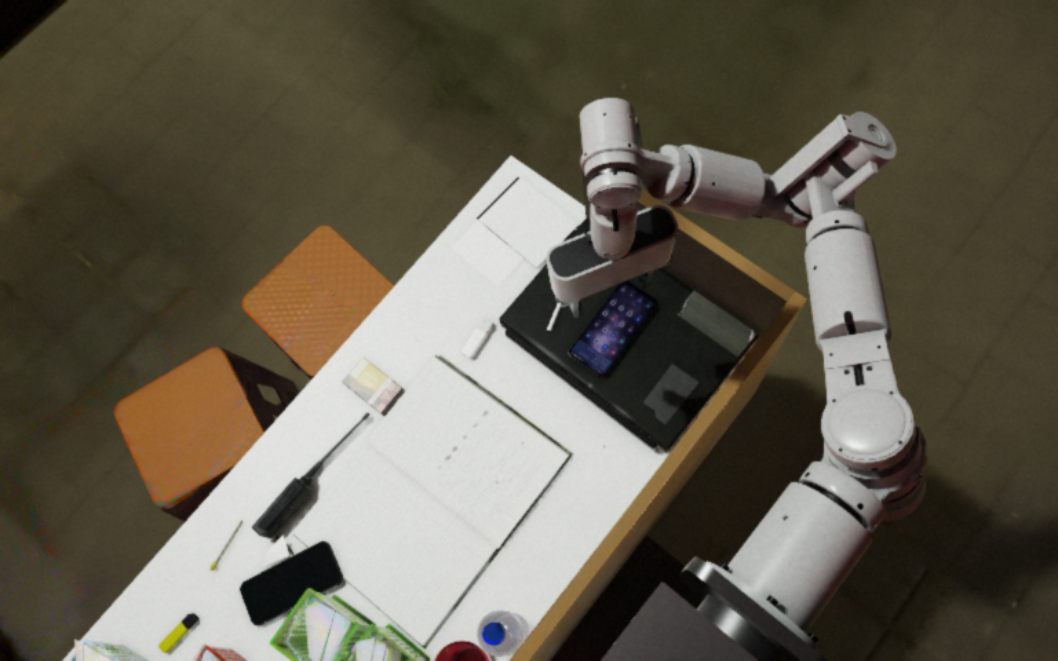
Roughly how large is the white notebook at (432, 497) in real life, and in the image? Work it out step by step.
True size ~ 38.6 cm
Edge pixels: (358, 591), (507, 404)
Size in the image = sqrt((507 - 358)**2 + (591 - 404)**2) = 239 px
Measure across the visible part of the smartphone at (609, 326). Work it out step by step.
True size ~ 7.5 cm
Edge pixels: (595, 315), (630, 341)
Size in the image = sqrt((630 - 595)**2 + (341 - 315)**2) = 44 px
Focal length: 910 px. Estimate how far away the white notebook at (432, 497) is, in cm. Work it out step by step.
Depth = focal length * true size / size in the image = 910 * 38.6 / 239 = 147.0 cm
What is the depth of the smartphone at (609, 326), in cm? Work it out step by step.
Depth = focal length * true size / size in the image = 910 * 7.5 / 44 = 155.1 cm
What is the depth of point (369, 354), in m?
1.596
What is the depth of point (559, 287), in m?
1.105
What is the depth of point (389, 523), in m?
1.493
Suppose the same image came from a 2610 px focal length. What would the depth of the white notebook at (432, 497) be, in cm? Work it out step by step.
Depth = focal length * true size / size in the image = 2610 * 38.6 / 239 = 421.5 cm
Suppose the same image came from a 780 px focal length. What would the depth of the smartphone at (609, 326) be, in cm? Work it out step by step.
Depth = focal length * true size / size in the image = 780 * 7.5 / 44 = 133.0 cm
